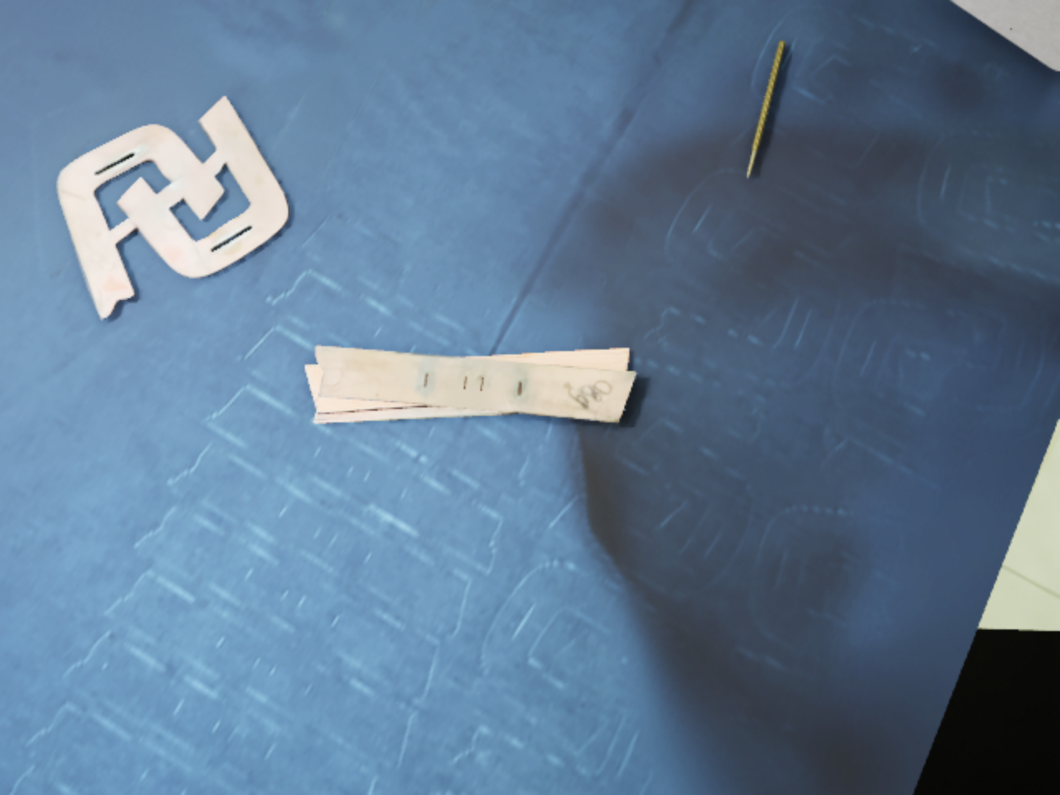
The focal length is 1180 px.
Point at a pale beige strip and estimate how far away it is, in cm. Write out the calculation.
Location: (370, 416)
Edges: (314, 417), (481, 410)
Size in the image = sqrt((481 - 314)^2 + (417 - 410)^2) = 167 px
Physical size ≈ 10.1 cm
Distance from the camera = focal length * physical size / size in the image = 1180 * 10.1 / 167 = 71.4 cm
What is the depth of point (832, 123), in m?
0.777
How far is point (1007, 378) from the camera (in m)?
0.740
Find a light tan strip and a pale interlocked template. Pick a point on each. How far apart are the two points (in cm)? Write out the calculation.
Light tan strip: at (613, 355), depth ≈ 72.9 cm
Pale interlocked template: at (143, 216), depth ≈ 73.8 cm
Difference across the image ≈ 30.7 cm
Depth difference = 73.8 - 72.9 = 0.9 cm
Distance = sqrt(difference across the image^2 + depth difference^2) = sqrt(30.7^2 + 0.9^2) = 30.7 cm
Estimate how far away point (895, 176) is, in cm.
77.0
